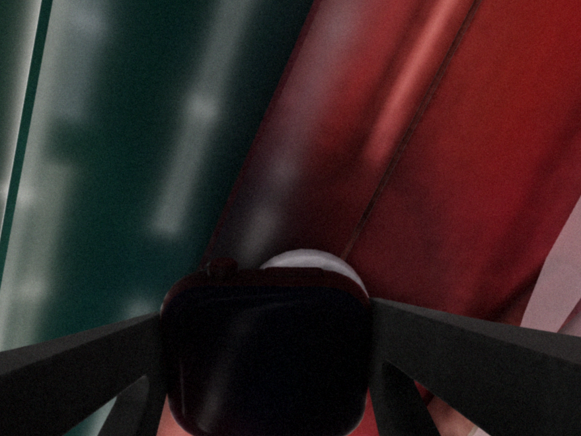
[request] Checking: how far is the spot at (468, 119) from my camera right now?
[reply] about 77 millimetres
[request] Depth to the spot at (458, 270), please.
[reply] about 85 millimetres
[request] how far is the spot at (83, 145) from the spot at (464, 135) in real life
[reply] about 102 millimetres
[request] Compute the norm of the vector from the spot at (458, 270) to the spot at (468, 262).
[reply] about 3 millimetres
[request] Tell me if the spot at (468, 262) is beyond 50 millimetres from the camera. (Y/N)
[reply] Y
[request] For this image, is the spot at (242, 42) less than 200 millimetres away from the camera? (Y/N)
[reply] Y
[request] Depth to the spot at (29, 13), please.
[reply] about 96 millimetres
